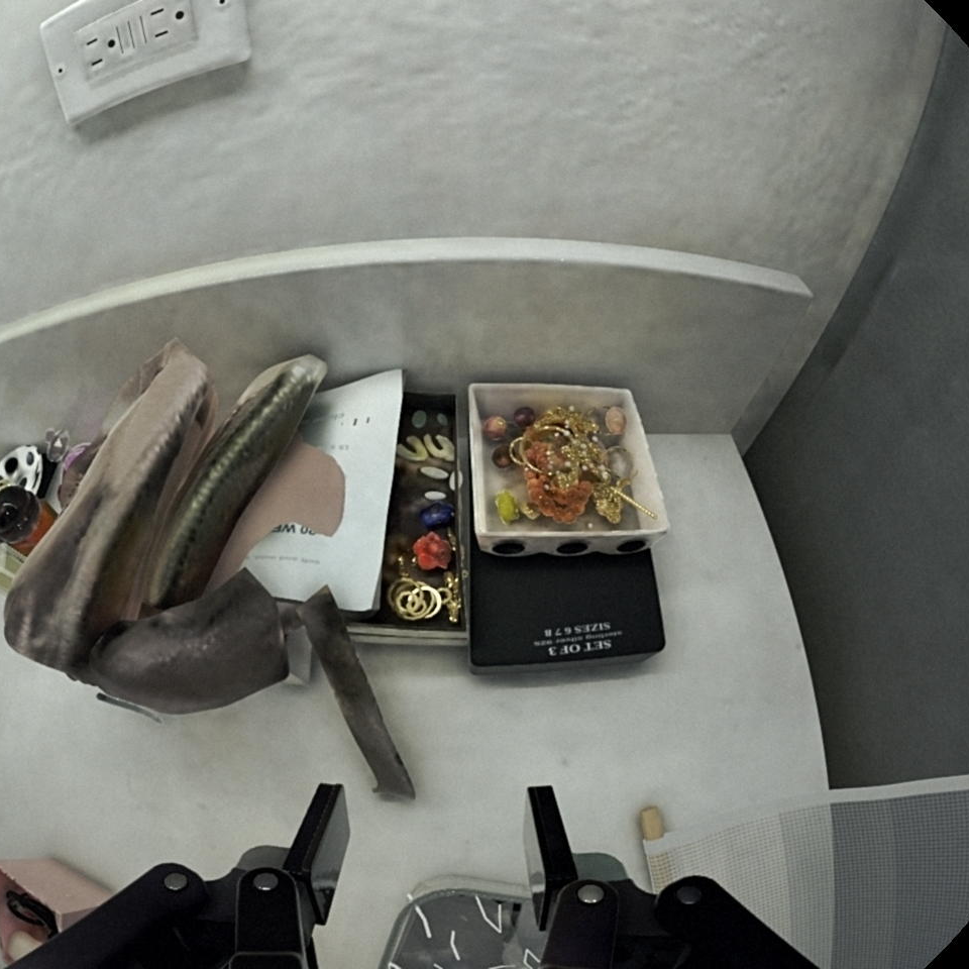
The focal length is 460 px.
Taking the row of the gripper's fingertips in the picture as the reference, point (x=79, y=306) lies above it.
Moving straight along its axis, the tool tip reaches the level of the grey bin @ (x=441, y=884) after 2.3 inches.
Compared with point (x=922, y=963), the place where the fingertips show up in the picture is higher.
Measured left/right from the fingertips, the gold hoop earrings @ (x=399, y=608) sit 1.0 inches left.
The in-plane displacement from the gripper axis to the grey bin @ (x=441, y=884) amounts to 0.1 inches left and 4.1 inches down.
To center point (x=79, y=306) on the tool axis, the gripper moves 9.7 inches left and 8.2 inches up.
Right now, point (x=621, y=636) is 6.2 inches from the gripper tips.
